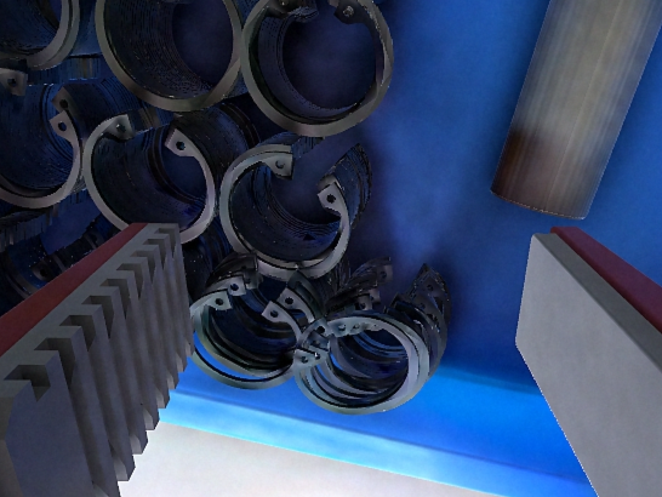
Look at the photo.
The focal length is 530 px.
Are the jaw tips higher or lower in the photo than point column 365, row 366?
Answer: higher
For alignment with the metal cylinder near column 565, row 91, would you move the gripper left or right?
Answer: right
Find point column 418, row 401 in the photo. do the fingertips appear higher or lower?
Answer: higher
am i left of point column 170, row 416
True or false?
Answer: false
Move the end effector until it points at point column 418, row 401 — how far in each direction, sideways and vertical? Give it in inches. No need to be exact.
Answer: 1 inch right; 3 inches down
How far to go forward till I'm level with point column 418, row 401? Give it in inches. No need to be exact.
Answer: 3 inches
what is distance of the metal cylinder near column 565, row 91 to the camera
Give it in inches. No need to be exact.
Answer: 5 inches
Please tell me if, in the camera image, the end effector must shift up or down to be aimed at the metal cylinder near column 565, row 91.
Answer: up
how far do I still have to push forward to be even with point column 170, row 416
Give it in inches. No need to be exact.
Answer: 2 inches
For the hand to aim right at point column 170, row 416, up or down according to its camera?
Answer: down
